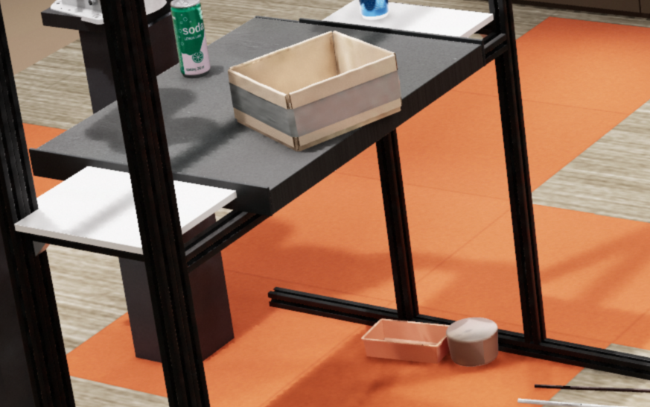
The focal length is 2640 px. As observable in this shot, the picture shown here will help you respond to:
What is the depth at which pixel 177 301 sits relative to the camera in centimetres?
401.1

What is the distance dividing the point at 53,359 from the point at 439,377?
0.97m

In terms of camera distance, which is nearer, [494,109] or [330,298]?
[330,298]

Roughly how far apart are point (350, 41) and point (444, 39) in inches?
10.37

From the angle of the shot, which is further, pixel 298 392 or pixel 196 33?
pixel 298 392

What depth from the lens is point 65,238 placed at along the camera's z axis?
4060mm

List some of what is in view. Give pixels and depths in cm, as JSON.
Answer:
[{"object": "box", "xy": [285, 104], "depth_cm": 419.1}, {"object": "blue can", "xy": [377, 3], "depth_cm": 473.4}, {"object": "green can", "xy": [195, 45], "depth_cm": 455.0}]

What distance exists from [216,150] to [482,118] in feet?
6.22

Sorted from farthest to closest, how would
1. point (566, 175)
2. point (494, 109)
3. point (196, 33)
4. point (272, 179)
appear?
1. point (494, 109)
2. point (566, 175)
3. point (196, 33)
4. point (272, 179)

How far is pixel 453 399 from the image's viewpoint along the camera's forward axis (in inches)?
191.74

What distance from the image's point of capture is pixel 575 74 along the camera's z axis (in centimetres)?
625.5

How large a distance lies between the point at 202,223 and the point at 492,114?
1223 mm

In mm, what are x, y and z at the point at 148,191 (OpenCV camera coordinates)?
(-262, -18, 3916)

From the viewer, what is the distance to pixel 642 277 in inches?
205.87

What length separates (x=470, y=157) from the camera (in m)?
5.88

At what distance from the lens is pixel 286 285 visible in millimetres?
5401

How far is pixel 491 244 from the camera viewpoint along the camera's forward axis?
5459mm

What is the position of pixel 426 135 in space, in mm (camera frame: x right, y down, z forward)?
(232, -156, 6033)
